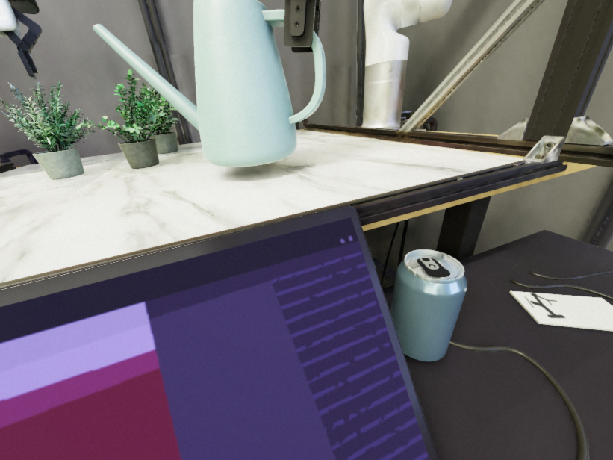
[request] Does the surface at (234, 205) appear closer to the camera than the green spiky potted plant located at (56, 160) in this picture?
[reply] Yes
[request] Please determine how far apart the green spiky potted plant located at (56, 160) and the drink can located at (422, 285) are. Use m.
[reply] 0.626 m
[request] quick q: the pale teal watering can located at (236, 131) farther from cam than the card located at (586, 311)?
[reply] No
[request] Roughly how far is the pale teal watering can located at (236, 131) from the card located at (586, 311) in the actual scene, in m?
[reply] 0.517 m
